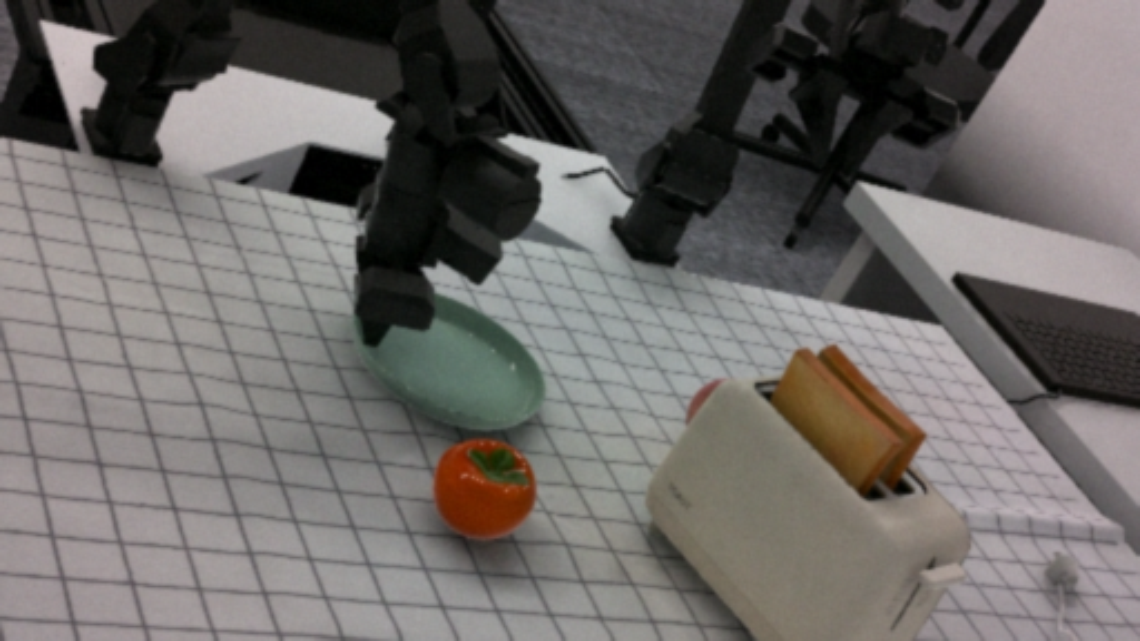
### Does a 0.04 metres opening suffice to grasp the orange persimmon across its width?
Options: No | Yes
No

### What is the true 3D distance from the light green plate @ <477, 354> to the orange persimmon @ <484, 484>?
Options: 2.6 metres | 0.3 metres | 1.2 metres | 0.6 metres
0.3 metres

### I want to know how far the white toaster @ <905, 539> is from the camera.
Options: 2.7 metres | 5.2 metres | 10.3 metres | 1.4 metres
1.4 metres

